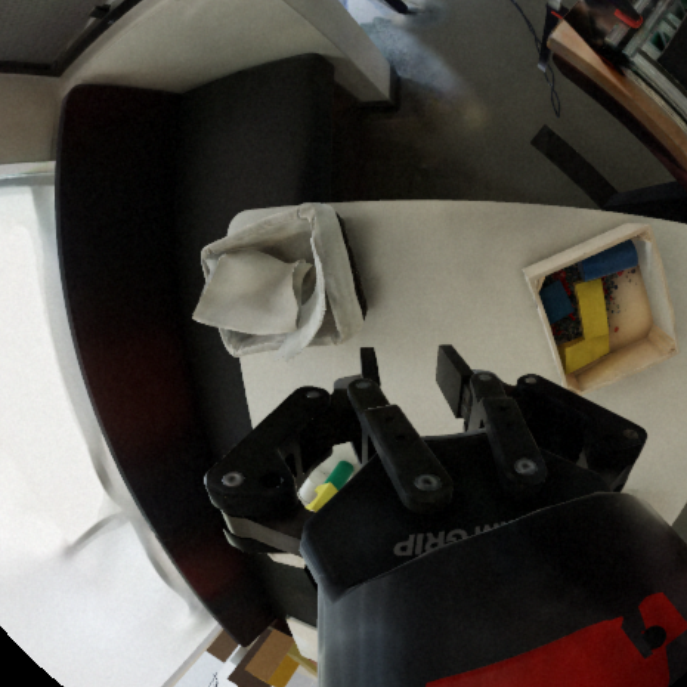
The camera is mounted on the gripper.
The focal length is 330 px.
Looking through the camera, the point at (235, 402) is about 38.3 in away.
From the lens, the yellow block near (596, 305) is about 10.4 in away.
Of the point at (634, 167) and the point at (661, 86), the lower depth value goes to the point at (661, 86).
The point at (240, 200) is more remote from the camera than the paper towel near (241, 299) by 13.9 in.
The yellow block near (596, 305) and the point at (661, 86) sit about 10.2 in from each other.
